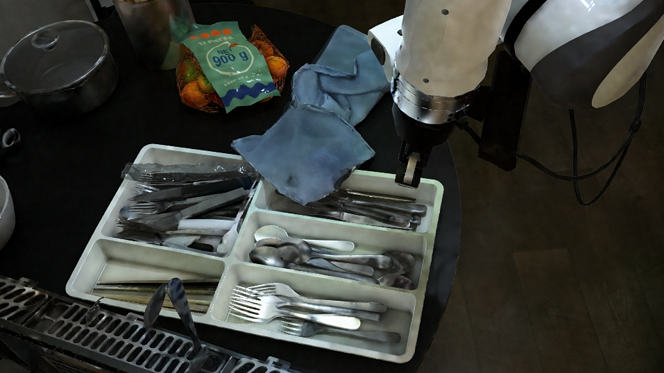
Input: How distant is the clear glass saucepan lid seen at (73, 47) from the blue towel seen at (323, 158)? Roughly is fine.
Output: approx 53 centimetres
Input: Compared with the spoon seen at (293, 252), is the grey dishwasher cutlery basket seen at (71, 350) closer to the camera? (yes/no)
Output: Yes.
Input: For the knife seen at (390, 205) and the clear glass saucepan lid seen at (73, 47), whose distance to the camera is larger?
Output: My answer is the clear glass saucepan lid.
